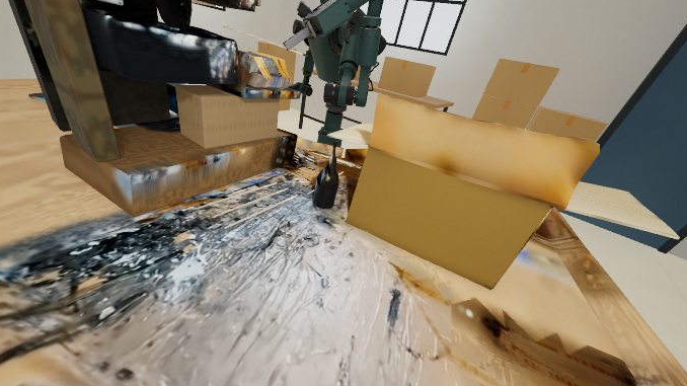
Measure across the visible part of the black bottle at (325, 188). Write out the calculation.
Real span ≈ 9.6 cm
Opposite edges: (322, 208), (330, 166)
Span in pixels = √((330 − 322)² + (208 − 166)²) = 43 px
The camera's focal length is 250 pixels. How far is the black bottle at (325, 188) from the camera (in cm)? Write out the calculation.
Depth = focal length × real span / span in pixels = 250 × 9.6 / 43 = 55.8 cm
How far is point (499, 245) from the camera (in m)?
0.413
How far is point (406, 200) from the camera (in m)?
0.454
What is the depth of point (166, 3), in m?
0.384
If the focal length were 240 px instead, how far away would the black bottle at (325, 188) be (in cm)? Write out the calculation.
Depth = focal length × real span / span in pixels = 240 × 9.6 / 43 = 53.6 cm
